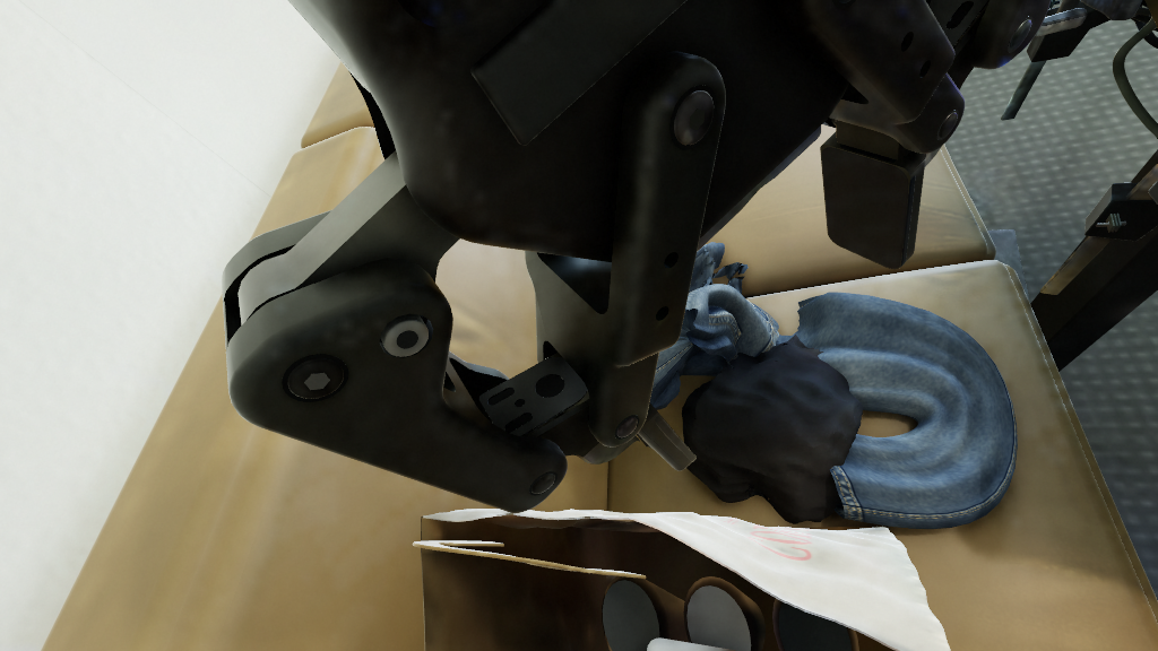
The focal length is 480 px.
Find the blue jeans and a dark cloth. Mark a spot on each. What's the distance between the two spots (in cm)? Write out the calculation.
Blue jeans: pixel (875, 357), depth ≈ 52.2 cm
Dark cloth: pixel (783, 397), depth ≈ 51.5 cm
Offset across the image ≈ 11.3 cm
Depth offset = 52.2 − 51.5 = 0.7 cm
Distance = √(offset across the image² + depth offset²) = √(11.3² + 0.7²) = 11.3 cm
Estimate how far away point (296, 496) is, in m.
0.316
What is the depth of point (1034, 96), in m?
1.143
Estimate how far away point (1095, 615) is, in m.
0.417
